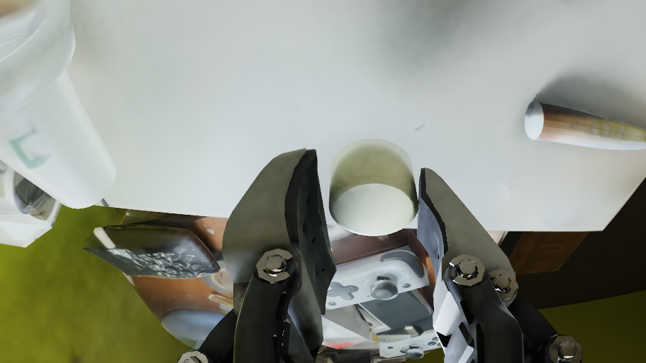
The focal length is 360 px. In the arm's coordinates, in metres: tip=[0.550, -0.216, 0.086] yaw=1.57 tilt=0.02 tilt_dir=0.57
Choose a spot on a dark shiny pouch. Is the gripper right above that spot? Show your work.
Dark shiny pouch: at (168, 258)
Spot straight below the gripper: (367, 109)
Offset right in the picture ≈ -0.145 m
Offset up in the picture ≈ -0.101 m
Picture right, in the arm's axes = (cos(yaw), sin(yaw)) = (cos(1.57), sin(1.57)) = (0.001, 1.000)
Picture up, in the arm's axes = (-sin(yaw), cos(yaw)) = (-1.000, 0.001)
Move = offset right × picture right + offset up × picture up = -0.145 × (0.001, 1.000) + (-0.101) × (-1.000, 0.001) = (0.101, -0.145) m
New position = tip + move = (0.550, -0.216) + (0.101, -0.145) = (0.651, -0.361) m
Length of the move = √(0.101² + (-0.145)²) = 0.177 m
Lined up (within 0.02 m)? 0.177 ≥ 0.02, so no
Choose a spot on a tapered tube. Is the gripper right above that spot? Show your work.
Tapered tube: at (602, 132)
Spot straight below the gripper: (367, 109)
Offset right in the picture ≈ 0.113 m
Offset up in the picture ≈ -0.006 m
Picture right, in the arm's axes = (cos(yaw), sin(yaw)) = (cos(1.57), sin(1.57)) = (0.001, 1.000)
Picture up, in the arm's axes = (-sin(yaw), cos(yaw)) = (-1.000, 0.001)
Move = offset right × picture right + offset up × picture up = 0.113 × (0.001, 1.000) + (-0.006) × (-1.000, 0.001) = (0.006, 0.113) m
New position = tip + move = (0.550, -0.216) + (0.006, 0.113) = (0.556, -0.103) m
Length of the move = √(0.006² + 0.113²) = 0.113 m
Lined up (within 0.02 m)? 0.113 ≥ 0.02, so no
